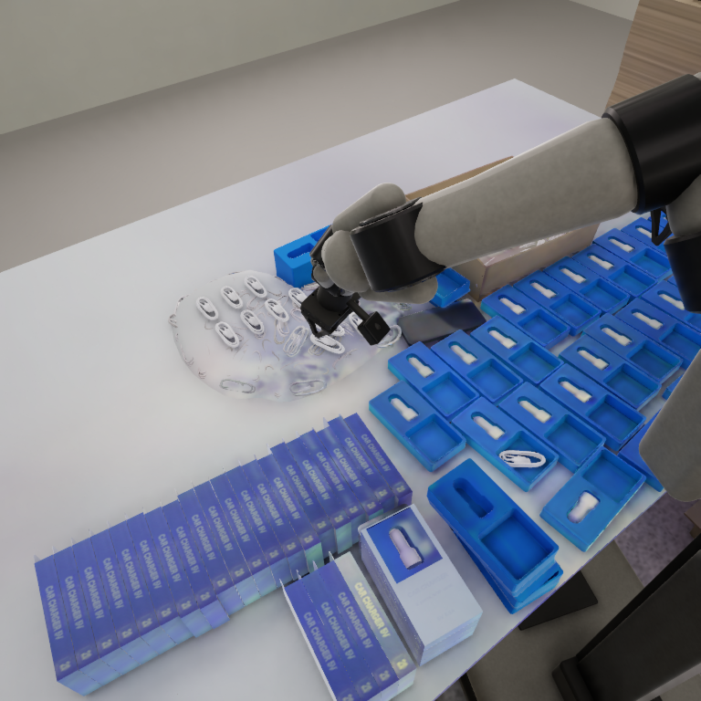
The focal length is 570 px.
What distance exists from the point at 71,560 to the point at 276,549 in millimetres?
270

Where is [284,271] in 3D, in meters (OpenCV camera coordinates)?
(-0.139, -0.166, 1.195)

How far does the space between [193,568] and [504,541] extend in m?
0.406

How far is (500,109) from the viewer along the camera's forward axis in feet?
5.690

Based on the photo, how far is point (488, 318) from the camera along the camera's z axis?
1.145 metres

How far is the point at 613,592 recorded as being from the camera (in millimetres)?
1320

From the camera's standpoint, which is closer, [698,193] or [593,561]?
[698,193]

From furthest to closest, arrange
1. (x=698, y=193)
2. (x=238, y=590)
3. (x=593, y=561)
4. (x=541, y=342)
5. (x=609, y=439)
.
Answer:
1. (x=593, y=561)
2. (x=541, y=342)
3. (x=609, y=439)
4. (x=238, y=590)
5. (x=698, y=193)

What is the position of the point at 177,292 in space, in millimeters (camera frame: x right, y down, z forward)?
(-372, -125, 1221)

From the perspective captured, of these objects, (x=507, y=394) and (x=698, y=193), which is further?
(x=507, y=394)

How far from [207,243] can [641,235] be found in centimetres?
98.8

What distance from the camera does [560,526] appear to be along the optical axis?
0.832 m

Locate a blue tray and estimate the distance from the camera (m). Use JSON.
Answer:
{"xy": [616, 276], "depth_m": 1.211}

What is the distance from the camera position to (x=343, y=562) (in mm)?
740

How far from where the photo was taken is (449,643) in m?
0.722

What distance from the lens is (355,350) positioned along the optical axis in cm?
107.3

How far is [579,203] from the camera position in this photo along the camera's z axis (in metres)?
0.436

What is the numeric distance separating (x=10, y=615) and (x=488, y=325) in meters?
0.904
